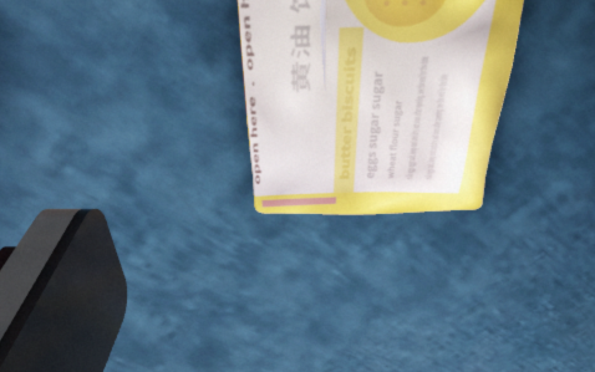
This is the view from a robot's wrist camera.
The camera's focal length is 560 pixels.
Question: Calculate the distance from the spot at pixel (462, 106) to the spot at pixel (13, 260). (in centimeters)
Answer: Roughly 13.5 cm

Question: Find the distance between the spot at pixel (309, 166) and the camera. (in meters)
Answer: Roughly 0.189 m

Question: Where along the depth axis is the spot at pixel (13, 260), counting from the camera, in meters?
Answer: Roughly 0.073 m

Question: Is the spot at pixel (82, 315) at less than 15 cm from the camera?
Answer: Yes

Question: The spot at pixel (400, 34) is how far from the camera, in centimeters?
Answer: Roughly 15.8 cm

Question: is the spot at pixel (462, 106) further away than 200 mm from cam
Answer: No

